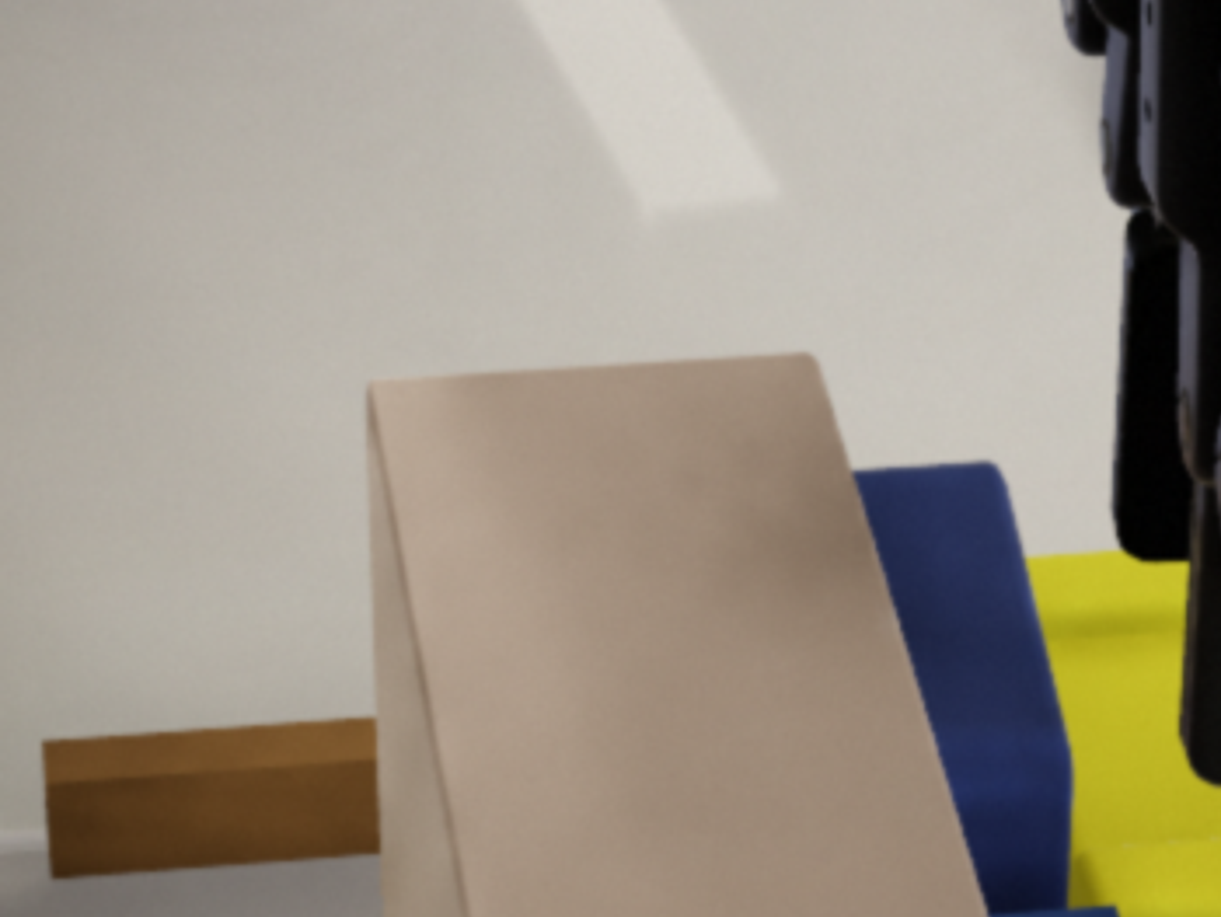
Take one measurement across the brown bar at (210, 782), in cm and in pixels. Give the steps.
True size ~ 1.5 cm
Edge pixels: (207, 728), (217, 867)
Size in pixels = sqrt((217 - 207)**2 + (867 - 728)**2) = 139 px
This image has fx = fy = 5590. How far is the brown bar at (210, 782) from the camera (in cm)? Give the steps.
Distance from the camera = focal length * true size / size in pixels = 5590 * 1.5 / 139 = 60.3 cm
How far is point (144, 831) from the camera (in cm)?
60.5
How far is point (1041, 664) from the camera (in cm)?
56.0
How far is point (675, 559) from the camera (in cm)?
52.1
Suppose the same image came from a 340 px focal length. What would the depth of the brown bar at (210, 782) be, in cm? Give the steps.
Distance from the camera = focal length * true size / size in pixels = 340 * 1.5 / 139 = 3.7 cm
